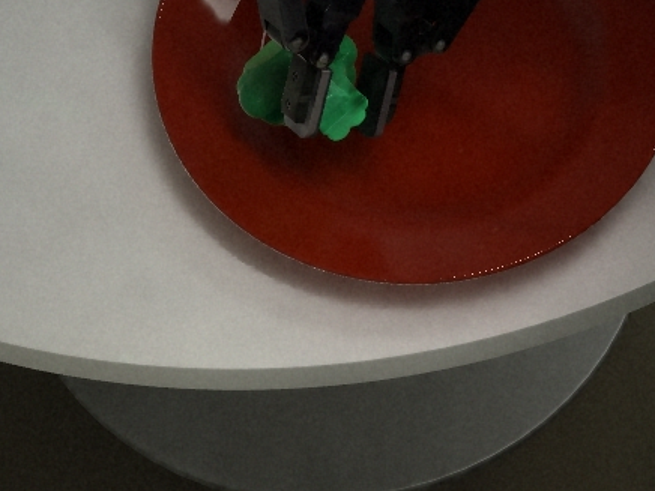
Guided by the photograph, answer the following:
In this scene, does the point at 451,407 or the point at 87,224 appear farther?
the point at 451,407

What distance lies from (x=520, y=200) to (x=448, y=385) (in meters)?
0.770

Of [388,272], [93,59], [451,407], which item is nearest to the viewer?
[388,272]

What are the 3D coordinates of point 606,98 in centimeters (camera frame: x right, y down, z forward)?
(13.7, -7.3, 141.5)

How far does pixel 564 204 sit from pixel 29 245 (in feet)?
0.863

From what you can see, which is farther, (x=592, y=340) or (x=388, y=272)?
(x=592, y=340)

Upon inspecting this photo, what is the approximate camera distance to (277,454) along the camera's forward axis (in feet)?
7.007

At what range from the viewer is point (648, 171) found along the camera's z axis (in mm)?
1414

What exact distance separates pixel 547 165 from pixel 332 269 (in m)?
0.125

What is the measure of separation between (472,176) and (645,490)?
757mm

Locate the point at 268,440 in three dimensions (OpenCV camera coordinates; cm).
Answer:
(-4.4, 14.6, 214.1)

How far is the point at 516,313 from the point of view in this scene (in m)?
1.383

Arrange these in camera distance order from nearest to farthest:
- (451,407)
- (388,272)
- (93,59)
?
(388,272) < (93,59) < (451,407)

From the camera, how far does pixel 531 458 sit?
2138 millimetres

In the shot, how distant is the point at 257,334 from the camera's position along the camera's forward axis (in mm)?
1384

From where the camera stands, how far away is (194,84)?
1.421 m

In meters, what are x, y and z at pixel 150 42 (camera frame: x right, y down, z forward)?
(-0.090, -0.103, 1.459)

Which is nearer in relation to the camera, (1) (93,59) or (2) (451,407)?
(1) (93,59)

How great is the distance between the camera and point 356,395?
84.72 inches

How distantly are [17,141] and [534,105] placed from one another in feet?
0.851

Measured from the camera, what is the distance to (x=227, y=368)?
54.24 inches

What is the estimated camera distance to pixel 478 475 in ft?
7.002

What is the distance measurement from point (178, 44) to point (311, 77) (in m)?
0.111
